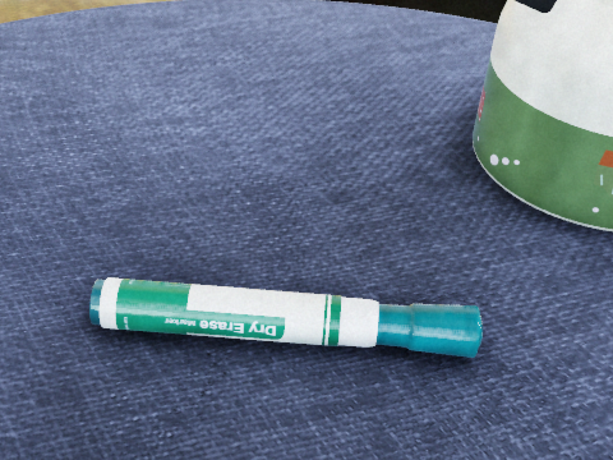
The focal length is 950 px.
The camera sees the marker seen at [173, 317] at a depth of 13 in.
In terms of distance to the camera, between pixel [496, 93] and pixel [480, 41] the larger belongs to pixel [480, 41].
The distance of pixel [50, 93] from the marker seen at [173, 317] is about 7 in.
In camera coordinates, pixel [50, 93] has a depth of 18 in.
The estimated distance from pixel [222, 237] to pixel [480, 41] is 9 in.
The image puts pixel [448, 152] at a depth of 17 in.
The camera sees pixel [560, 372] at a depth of 13 in.
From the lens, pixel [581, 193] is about 15 in away.
